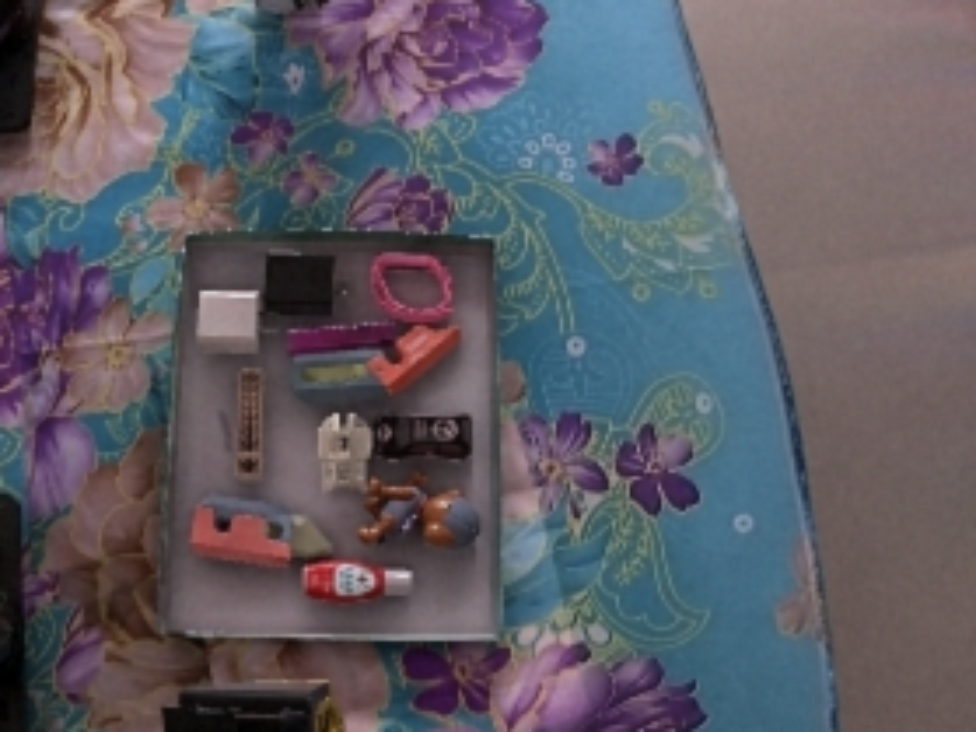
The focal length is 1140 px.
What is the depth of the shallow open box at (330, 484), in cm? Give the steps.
Actual size ≈ 30.4 cm
Edges: (330, 228), (330, 640)
Size in the image = 640 − 228 = 412 px
Depth = focal length × actual size / size in the image = 1140 × 30.4 / 412 = 84.1 cm
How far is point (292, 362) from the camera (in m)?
0.835
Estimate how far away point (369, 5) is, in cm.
93.7
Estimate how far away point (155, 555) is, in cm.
79.0
